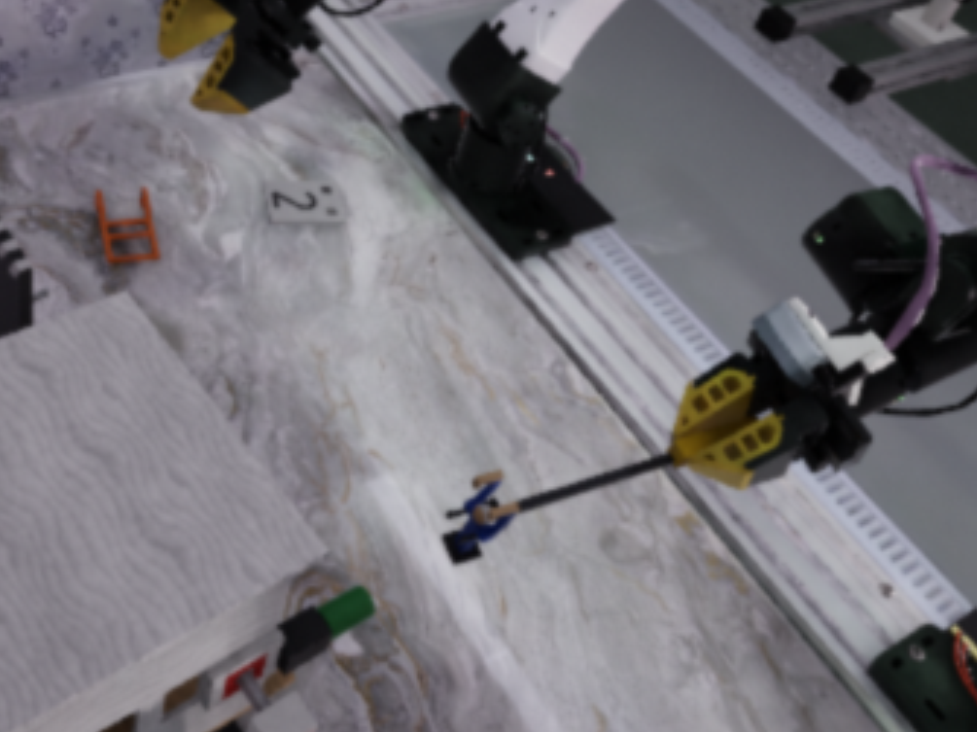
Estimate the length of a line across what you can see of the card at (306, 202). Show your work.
Real size ≈ 6.7 cm
Edges: (265, 202), (340, 202)
Apparent size = 340 - 265 = 75 px
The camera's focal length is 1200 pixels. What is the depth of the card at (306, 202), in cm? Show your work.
Depth = focal length × real size / apparent size = 1200 × 6.7 / 75 = 107.2 cm
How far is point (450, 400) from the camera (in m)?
0.933
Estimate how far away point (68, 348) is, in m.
0.645
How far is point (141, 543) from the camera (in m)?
0.565
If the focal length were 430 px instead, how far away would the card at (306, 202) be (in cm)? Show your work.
Depth = focal length × real size / apparent size = 430 × 6.7 / 75 = 38.4 cm
